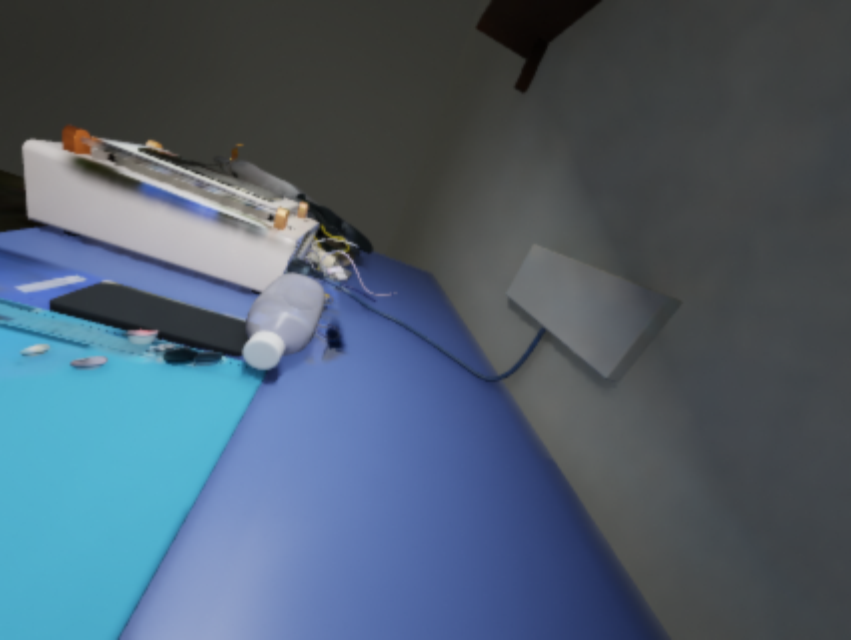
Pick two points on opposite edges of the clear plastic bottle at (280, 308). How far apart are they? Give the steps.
Actual span: about 6.1 cm
Opposite edges: (257, 297), (317, 326)
Span in the image = sqrt((317 - 257)^2 + (326 - 297)^2) = 67 px
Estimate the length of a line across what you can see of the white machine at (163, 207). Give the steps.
Actual span: about 11.4 cm
Opposite edges: (148, 257), (177, 166)
Span in the image = sqrt((177 - 148)^2 + (257 - 166)^2) = 96 px
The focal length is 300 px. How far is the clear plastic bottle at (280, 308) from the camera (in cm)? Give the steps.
Depth = focal length * actual span / span in the image = 300 * 6.1 / 67 = 27.3 cm
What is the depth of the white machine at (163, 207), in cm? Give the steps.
Depth = focal length * actual span / span in the image = 300 * 11.4 / 96 = 35.6 cm
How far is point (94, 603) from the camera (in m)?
0.12
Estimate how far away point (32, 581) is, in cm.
11.6
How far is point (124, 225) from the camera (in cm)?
34.0
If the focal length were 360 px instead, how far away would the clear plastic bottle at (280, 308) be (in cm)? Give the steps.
Depth = focal length * actual span / span in the image = 360 * 6.1 / 67 = 32.8 cm
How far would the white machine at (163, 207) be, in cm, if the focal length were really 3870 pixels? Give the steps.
Depth = focal length * actual span / span in the image = 3870 * 11.4 / 96 = 459.6 cm
